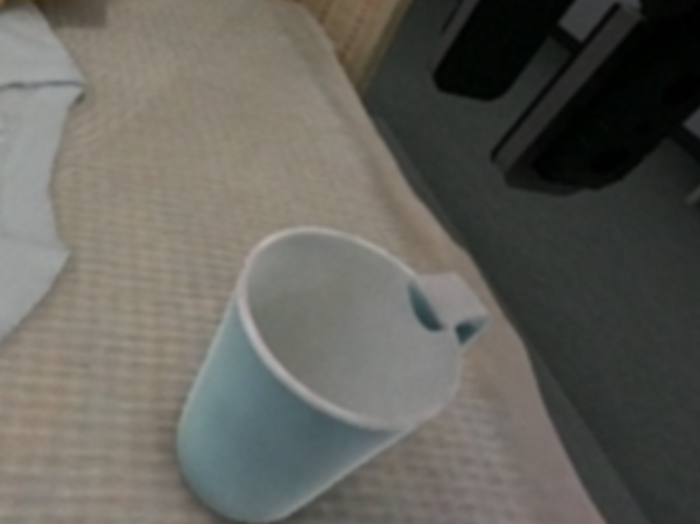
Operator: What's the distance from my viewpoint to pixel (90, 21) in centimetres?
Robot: 44.6
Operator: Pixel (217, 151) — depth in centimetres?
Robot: 40.4
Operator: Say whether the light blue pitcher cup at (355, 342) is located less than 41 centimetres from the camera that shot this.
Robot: yes
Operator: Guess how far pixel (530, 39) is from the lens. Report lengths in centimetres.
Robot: 15.5
